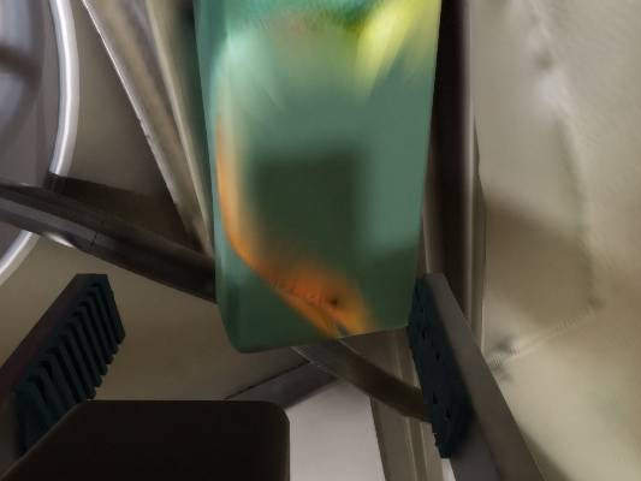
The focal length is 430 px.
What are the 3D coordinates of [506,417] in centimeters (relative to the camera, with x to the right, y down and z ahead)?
(3.6, 3.4, 8.4)

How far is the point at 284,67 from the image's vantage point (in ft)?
0.32

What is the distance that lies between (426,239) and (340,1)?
0.17 metres

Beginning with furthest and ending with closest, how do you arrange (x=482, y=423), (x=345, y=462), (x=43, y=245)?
(x=345, y=462) → (x=43, y=245) → (x=482, y=423)

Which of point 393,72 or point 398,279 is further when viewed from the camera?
point 398,279

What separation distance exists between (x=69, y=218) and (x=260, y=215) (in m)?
0.09

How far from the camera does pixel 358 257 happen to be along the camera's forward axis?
0.437 feet

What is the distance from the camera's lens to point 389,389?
22.8cm

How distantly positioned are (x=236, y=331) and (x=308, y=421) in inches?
6.67

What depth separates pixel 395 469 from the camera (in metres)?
0.41

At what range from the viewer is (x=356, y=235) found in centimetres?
12.8

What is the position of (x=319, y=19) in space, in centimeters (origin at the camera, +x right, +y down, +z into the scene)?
(0.0, -4.9, 9.6)

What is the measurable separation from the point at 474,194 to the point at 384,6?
0.11m

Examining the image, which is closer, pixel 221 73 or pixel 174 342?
pixel 221 73

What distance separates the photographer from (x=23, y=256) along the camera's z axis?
0.598 ft

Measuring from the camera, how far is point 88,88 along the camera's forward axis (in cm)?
16.1

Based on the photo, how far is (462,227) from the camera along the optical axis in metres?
0.21
